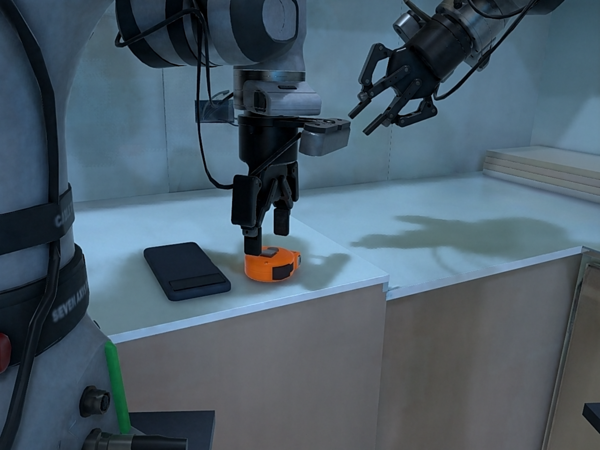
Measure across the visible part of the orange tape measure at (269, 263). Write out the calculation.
Physical size ~ 7.9 cm
Opposite edges: (244, 263), (299, 265)
Apparent size = sqrt((299 - 244)**2 + (265 - 263)**2) = 55 px
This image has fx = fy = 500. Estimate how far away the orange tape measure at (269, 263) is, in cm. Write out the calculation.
Distance from the camera = focal length * physical size / apparent size = 500 * 7.9 / 55 = 71.8 cm
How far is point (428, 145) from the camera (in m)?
1.427
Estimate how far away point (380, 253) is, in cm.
85.1
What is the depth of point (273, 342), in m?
0.637
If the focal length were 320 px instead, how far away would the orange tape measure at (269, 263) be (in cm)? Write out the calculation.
Distance from the camera = focal length * physical size / apparent size = 320 * 7.9 / 55 = 46.0 cm
